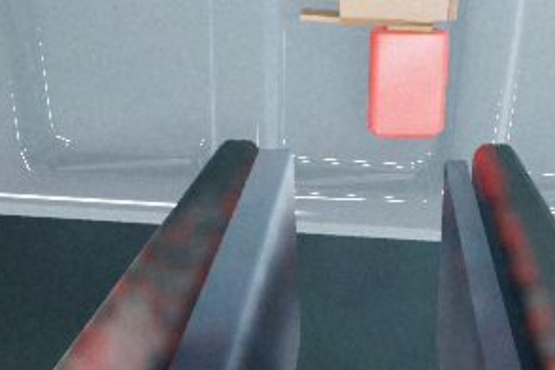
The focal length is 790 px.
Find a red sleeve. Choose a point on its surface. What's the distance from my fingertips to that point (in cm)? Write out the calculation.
Where the fingertips would meet: pixel (366, 249), depth: about 7.9 cm
Red sleeve: pixel (399, 93), depth: about 8.1 cm
Ahead = object depth - fingertip depth = 8.1 - 7.9 = 0.2 cm
Right of the fingertips: about 0.3 cm
Down from the fingertips: about -1.6 cm
Straight-line distance = sqrt(ahead^2 + right^2 + down^2) = sqrt(0.2^2 + 0.3^2 + (-1.6)^2) = 1.6 cm
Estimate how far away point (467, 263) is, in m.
0.056
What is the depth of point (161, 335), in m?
0.044
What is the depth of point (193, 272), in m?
0.051
